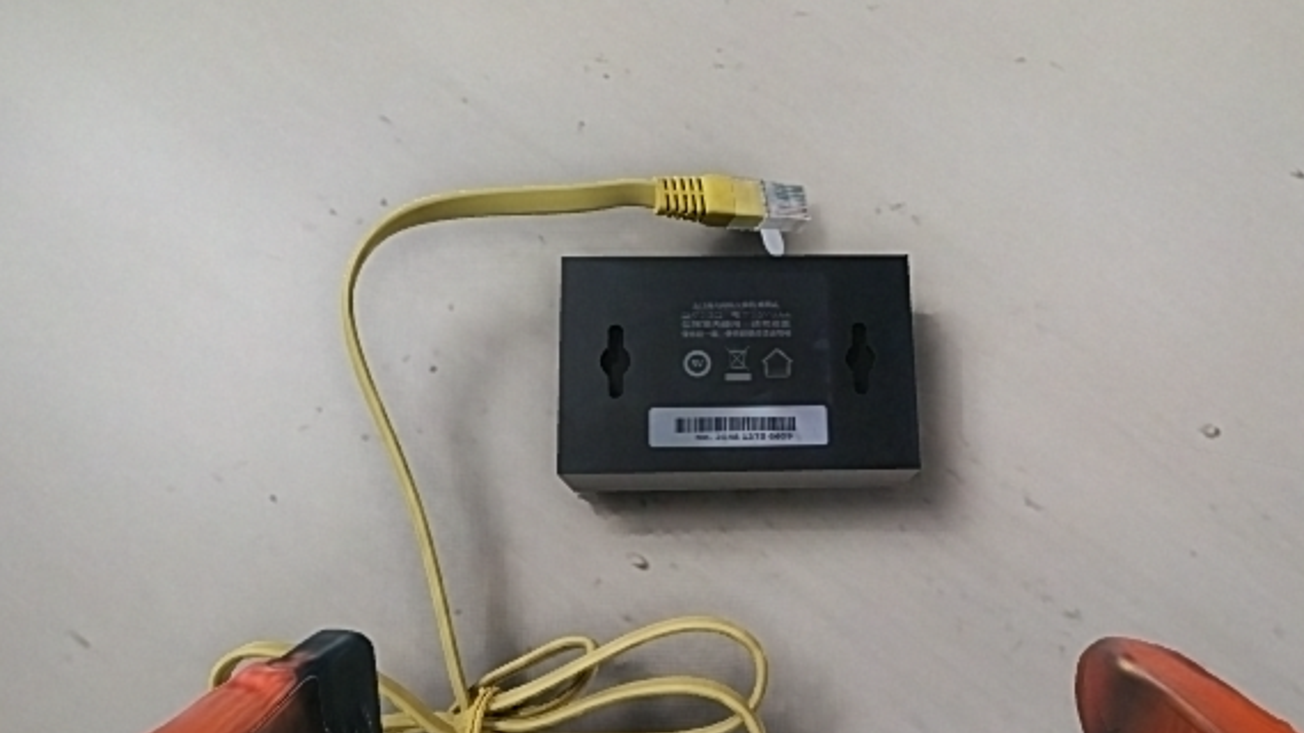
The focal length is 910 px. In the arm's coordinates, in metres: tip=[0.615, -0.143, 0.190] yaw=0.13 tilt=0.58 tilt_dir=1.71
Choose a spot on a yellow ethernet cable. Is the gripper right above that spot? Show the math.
Yellow ethernet cable: pixel (782, 207)
Spot straight below the gripper: (739, 671)
Error right in the image ≈ 0.007 m
Error up in the image ≈ 0.116 m
Image right, in the arm's axes = (cos(yaw), sin(yaw)) = (cos(0.13), sin(0.13)) = (0.992, 0.130)
Image up, in the arm's axes = (-sin(yaw), cos(yaw)) = (-0.130, 0.992)
Move = error right × image right + error up × image up = 0.007 × (0.992, 0.130) + 0.116 × (-0.130, 0.992) = (-0.008, 0.116) m
Goal = tip + move = (0.615, -0.143) + (-0.008, 0.116) = (0.607, -0.027) m
Length of the move = √((-0.008)² + 0.116²) = 0.116 m
Lined up (within 0.02 m)? 0.116 ≥ 0.02, so no
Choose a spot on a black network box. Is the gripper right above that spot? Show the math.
Black network box: pixel (835, 395)
Spot straight below the gripper: (739, 671)
Error right in the image ≈ 0.019 m
Error up in the image ≈ 0.063 m
Image right, in the arm's axes = (cos(yaw), sin(yaw)) = (cos(0.13), sin(0.13)) = (0.992, 0.130)
Image up, in the arm's axes = (-sin(yaw), cos(yaw)) = (-0.130, 0.992)
Move = error right × image right + error up × image up = 0.019 × (0.992, 0.130) + 0.063 × (-0.130, 0.992) = (0.011, 0.065) m
Goal = tip + move = (0.615, -0.143) + (0.011, 0.065) = (0.626, -0.078) m
Length of the move = √(0.011² + 0.065²) = 0.066 m
Lined up (within 0.02 m)? 0.066 ≥ 0.02, so no
